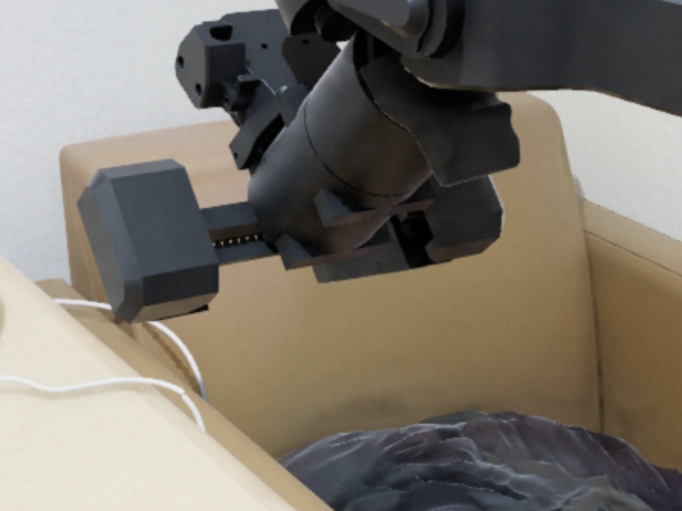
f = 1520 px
What's the depth of the spot at pixel (525,351) in this frame? Report lengths in meters. Round it.
Answer: About 1.7 m
How far off is the spot at pixel (123,84) from whoever took this picture? Report lengths in meters. Round it.
Answer: About 1.7 m
Guess how far the spot at pixel (22,60) is from the lens. Report lengths in meters. Round it.
Answer: About 1.6 m
Check whether the distance from the camera to the spot at pixel (477,375) is below 3.5 m. Reply YES or NO.
Answer: YES
distance camera the spot at pixel (265,374)
Report lengths in meters. Round it.
Answer: About 1.5 m
How far from the spot at pixel (265,374) is the spot at pixel (477,375)? Report lengths in meters. Round it.
Answer: About 0.3 m
I'd like the distance from the camera to the spot at pixel (55,123). Report lengths in meters. Round it.
Answer: About 1.6 m
